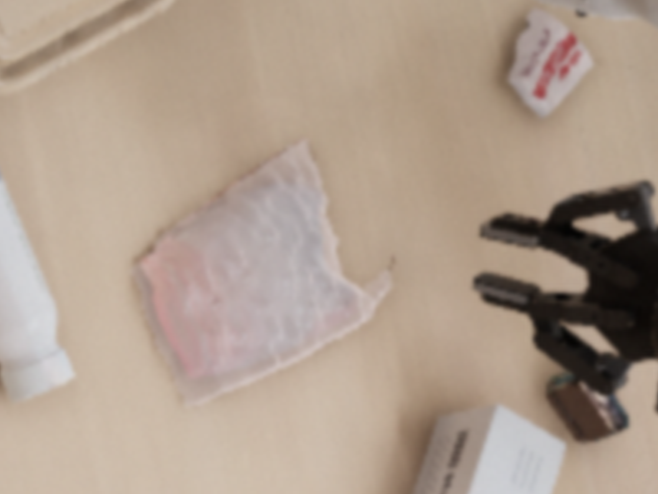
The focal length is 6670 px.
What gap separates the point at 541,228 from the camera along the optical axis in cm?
401.2

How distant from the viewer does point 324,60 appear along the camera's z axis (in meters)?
4.209

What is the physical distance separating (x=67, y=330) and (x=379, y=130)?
28.4 cm

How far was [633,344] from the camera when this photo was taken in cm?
400.1

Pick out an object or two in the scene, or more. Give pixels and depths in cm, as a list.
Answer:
- pale pink bag (205, 288): 410.2 cm
- white box (495, 482): 415.6 cm
- white bottle (27, 307): 398.0 cm

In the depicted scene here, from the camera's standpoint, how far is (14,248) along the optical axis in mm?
3981

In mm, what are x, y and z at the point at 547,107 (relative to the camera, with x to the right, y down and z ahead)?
(141, -90, 4295)

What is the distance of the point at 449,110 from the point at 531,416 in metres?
0.202

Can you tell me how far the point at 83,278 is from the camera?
4072 millimetres

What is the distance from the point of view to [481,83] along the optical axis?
4.283 meters

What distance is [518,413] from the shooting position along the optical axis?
4.256 meters

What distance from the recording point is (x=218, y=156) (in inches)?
163.30

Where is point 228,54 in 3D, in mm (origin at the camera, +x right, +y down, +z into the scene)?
(-63, -120, 4165)
